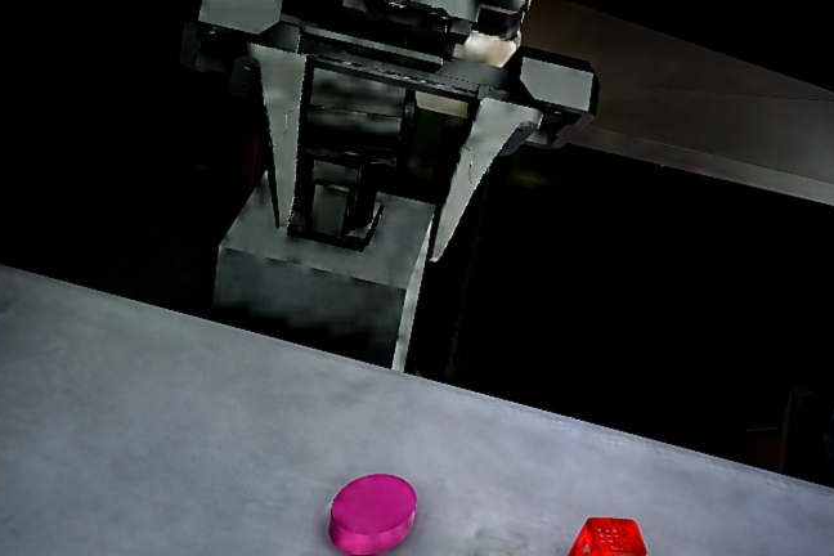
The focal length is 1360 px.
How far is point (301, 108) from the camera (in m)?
0.949
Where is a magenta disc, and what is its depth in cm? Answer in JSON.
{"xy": [384, 506], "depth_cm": 74.3}
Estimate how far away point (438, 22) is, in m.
0.602
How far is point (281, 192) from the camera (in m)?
0.593
